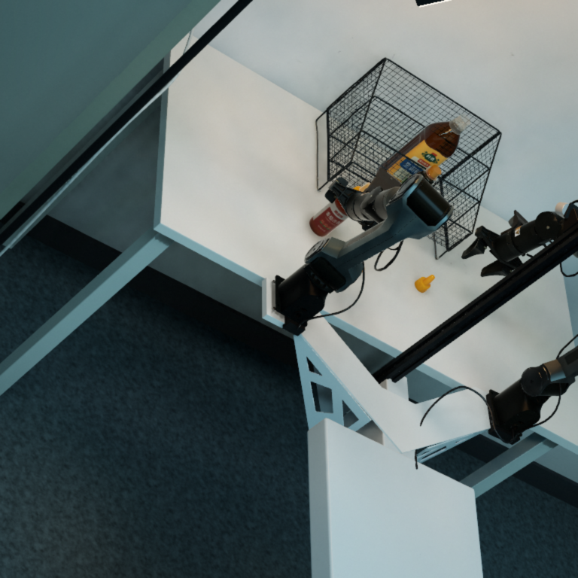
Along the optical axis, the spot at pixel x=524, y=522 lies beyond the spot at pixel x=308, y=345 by 1.51 meters.
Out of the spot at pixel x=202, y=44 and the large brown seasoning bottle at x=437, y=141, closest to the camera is the spot at pixel x=202, y=44.
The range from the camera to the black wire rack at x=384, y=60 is 3.96 meters.
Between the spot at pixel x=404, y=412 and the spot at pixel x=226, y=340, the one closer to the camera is the spot at pixel x=404, y=412.
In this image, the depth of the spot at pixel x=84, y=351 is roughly 4.32 meters.
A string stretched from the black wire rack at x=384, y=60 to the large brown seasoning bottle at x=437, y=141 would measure 0.21 meters.
